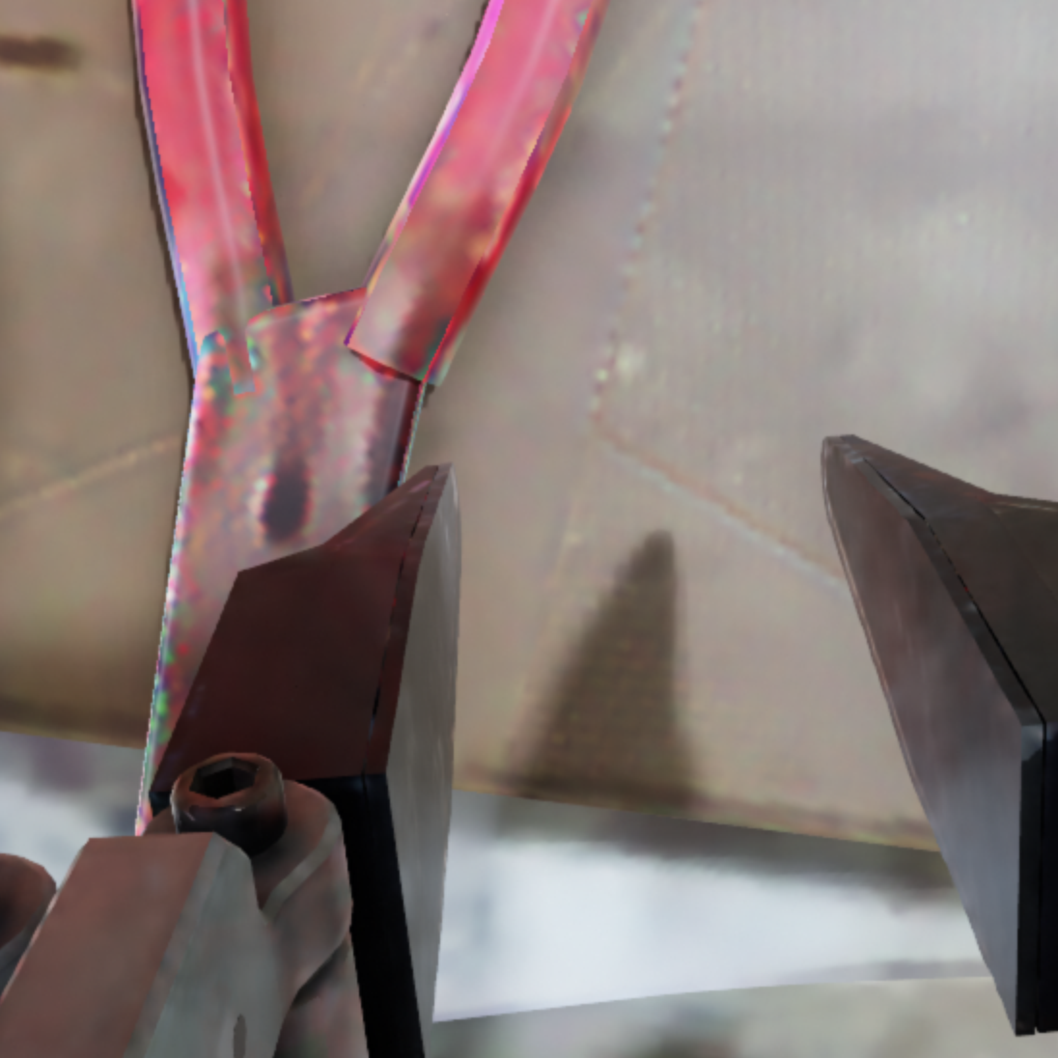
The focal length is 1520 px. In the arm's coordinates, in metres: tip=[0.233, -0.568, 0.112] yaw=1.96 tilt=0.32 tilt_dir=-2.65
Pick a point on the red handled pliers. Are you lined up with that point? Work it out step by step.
Red handled pliers: at (300, 431)
Going straight down, the gripper lands at: (635, 449)
Error right in the picture ≈ -0.038 m
Error up in the picture ≈ 0.006 m
Picture right, in the arm's axes = (cos(yaw), sin(yaw)) = (cos(1.96), sin(1.96)) = (-0.379, 0.925)
Picture up, in the arm's axes = (-sin(yaw), cos(yaw)) = (-0.925, -0.379)
Move = error right * picture right + error up * picture up = -0.038 * (-0.379, 0.925) + 0.006 * (-0.925, -0.379) = (0.009, -0.037) m
Target = tip + move = (0.233, -0.568) + (0.009, -0.037) = (0.242, -0.605) m
Length of the move = sqrt(0.009^2 + (-0.037)^2) = 0.038 m
Lined up (within 0.02 m)? 0.038 >= 0.02, so no
